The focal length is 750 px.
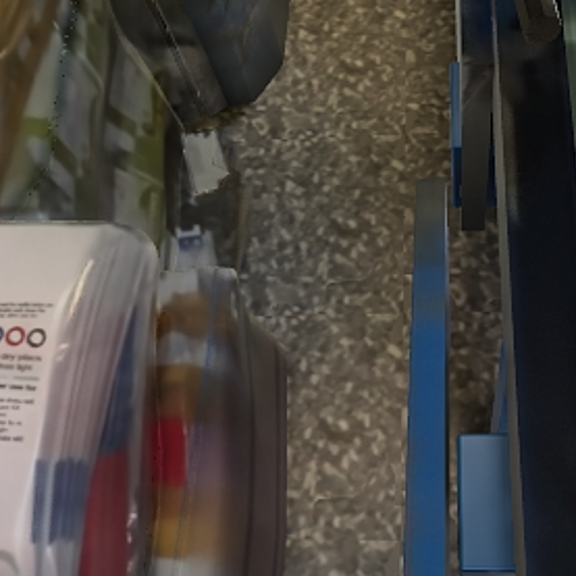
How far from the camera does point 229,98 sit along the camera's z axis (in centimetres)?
121.7

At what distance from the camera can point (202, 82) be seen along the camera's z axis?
116.8 centimetres

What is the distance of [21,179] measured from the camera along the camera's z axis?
0.788 m

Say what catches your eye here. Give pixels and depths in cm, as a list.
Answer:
- red blue wrapped pack [17, 464]: 55.1 cm

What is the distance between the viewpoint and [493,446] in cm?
26.5

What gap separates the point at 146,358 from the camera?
0.681 m

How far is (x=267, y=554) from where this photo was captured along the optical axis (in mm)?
811

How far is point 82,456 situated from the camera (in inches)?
22.97

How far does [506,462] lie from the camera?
0.261 metres
